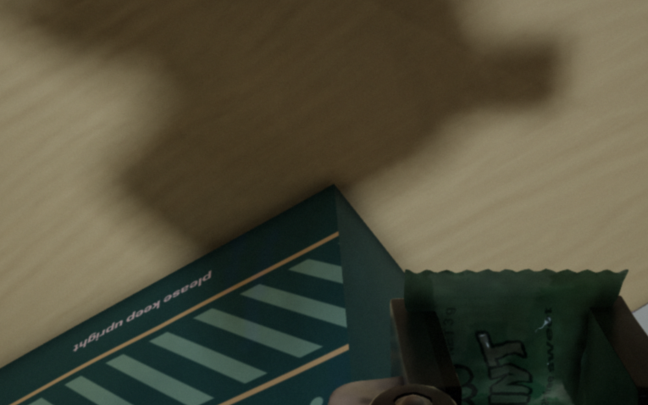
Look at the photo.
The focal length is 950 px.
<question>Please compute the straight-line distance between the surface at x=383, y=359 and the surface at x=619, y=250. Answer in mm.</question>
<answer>Around 144 mm</answer>
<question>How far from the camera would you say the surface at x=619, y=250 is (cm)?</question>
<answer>Around 43.8 cm</answer>
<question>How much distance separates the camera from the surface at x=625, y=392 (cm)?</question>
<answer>Around 13.8 cm</answer>
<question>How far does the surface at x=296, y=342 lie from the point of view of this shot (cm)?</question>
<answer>Around 35.1 cm</answer>
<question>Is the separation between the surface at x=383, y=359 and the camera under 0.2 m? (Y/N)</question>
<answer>N</answer>
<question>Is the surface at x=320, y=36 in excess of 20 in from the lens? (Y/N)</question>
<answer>N</answer>
